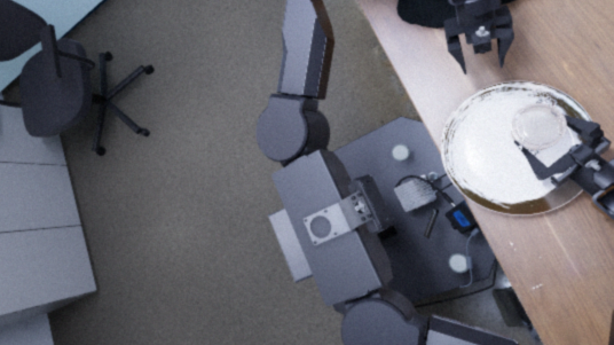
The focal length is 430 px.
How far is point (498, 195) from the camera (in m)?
0.859
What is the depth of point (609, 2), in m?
0.806
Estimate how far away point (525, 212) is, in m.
0.824
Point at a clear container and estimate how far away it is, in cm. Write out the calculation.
Location: (529, 123)
Endpoints: (526, 105), (549, 147)
Apparent size = √((549 - 526)² + (147 - 105)²) = 48 px
True size ≈ 7.9 cm
Distance from the camera = focal length × true size / apparent size = 430 × 7.9 / 48 = 70.8 cm
